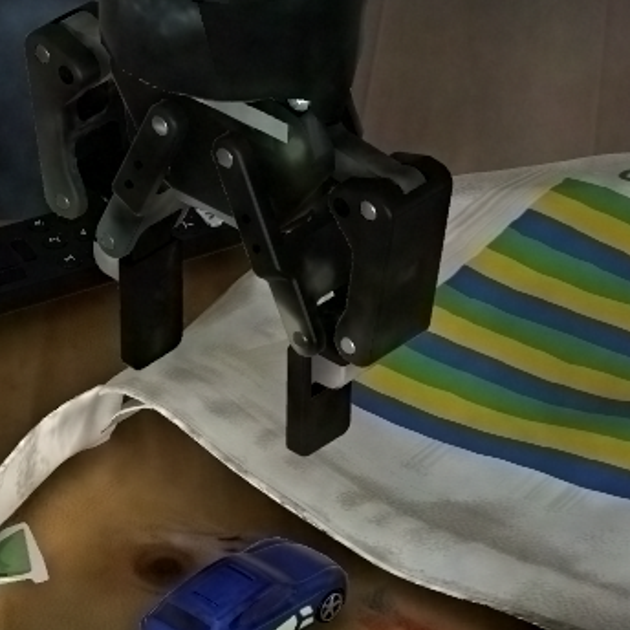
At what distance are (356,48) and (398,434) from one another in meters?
0.235

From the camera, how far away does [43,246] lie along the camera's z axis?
1.468m

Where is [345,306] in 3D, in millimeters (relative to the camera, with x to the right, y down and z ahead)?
(8, -2, 1217)

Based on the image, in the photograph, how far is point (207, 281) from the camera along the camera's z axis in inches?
58.23

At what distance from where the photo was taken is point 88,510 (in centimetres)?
136.8

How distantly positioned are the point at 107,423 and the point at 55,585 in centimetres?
7.3

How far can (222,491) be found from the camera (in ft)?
4.517

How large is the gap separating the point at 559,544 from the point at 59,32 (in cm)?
23.3

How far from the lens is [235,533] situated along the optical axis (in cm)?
135.8

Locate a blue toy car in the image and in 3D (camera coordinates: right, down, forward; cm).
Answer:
(266, 599), at (-1.5, 8.5, 129.6)

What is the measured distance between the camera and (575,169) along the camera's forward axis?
1.526 meters

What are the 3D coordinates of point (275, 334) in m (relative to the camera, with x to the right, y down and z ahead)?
(-0.013, 0.006, 1.429)

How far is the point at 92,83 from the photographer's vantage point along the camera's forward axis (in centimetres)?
124.3

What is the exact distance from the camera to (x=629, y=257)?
1.485 metres
